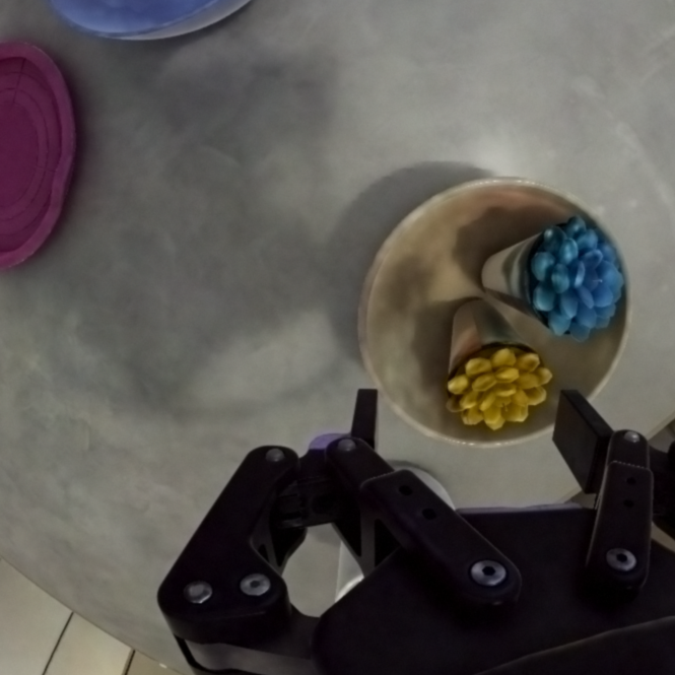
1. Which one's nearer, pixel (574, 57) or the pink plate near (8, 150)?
pixel (574, 57)
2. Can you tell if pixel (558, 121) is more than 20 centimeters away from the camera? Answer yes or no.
yes
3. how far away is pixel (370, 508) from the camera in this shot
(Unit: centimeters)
9.0
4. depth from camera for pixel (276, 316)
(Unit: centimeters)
30.5
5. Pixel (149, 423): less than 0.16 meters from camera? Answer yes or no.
no
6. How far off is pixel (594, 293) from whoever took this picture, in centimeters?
19.2
